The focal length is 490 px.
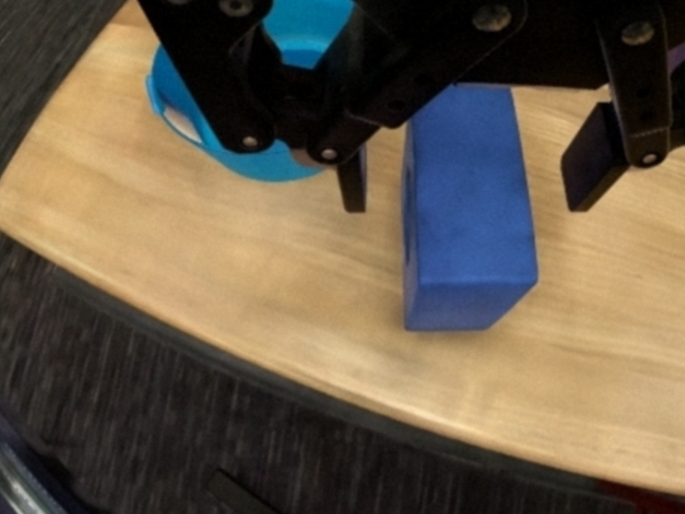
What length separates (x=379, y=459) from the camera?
1.09 m

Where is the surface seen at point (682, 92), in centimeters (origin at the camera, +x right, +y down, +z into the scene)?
(9.2, -4.4, 10.4)

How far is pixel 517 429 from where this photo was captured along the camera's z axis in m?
0.19

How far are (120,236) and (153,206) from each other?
23 millimetres

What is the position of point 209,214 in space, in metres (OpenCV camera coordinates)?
(-0.066, -0.021, 0.234)

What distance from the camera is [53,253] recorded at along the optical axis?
0.768ft

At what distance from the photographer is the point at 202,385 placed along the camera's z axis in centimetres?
117.8

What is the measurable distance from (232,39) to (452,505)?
1.19 m

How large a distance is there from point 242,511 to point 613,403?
3.339 feet

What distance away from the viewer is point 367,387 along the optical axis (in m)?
0.20

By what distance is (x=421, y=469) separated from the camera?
1.08 m

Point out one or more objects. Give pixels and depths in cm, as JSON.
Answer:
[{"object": "blue block", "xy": [484, 172], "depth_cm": 14.6}]

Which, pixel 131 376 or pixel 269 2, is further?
pixel 131 376

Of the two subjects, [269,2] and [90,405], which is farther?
[90,405]

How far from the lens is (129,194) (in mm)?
242

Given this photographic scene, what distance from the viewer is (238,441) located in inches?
44.41

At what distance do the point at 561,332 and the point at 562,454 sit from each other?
0.182 ft

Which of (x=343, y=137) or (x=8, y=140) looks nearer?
(x=343, y=137)
